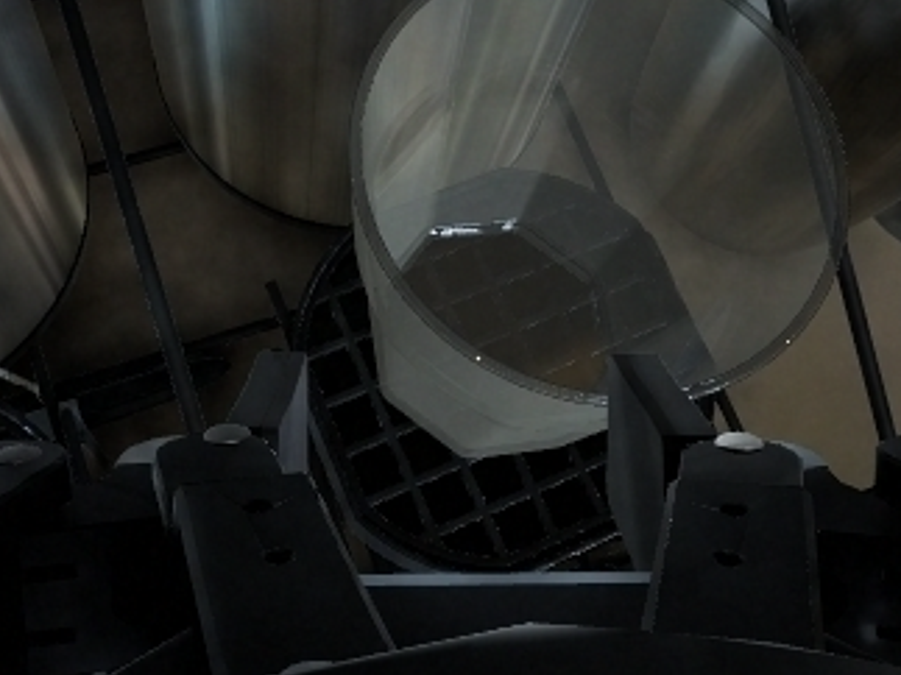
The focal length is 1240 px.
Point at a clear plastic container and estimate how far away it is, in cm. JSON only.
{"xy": [654, 165], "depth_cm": 28.8}
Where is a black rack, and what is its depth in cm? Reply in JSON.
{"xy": [179, 375], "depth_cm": 30.2}
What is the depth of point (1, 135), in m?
0.310
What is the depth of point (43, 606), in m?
0.120
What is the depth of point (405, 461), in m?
0.317
